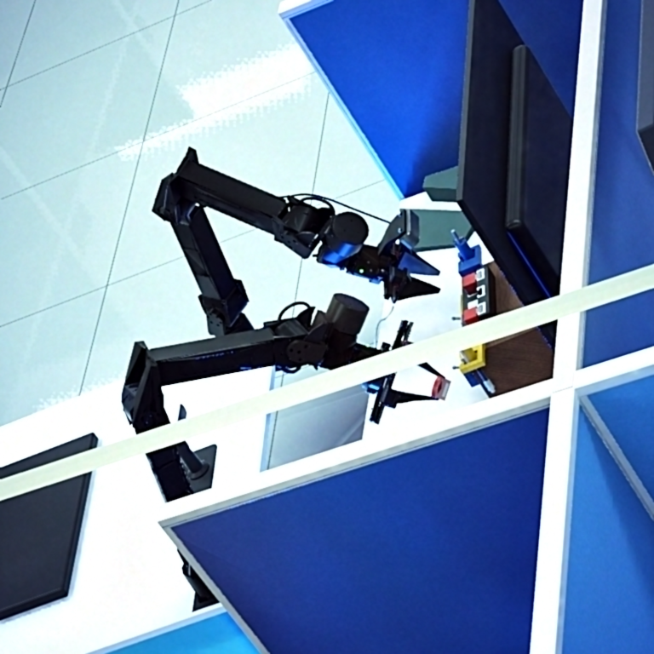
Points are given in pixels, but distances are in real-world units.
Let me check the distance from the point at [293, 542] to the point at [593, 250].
0.57 m
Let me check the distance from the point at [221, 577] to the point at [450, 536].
0.34 m
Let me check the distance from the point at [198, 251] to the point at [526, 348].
0.67 m
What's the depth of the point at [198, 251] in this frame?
4.35 m
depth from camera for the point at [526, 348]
3.97 m
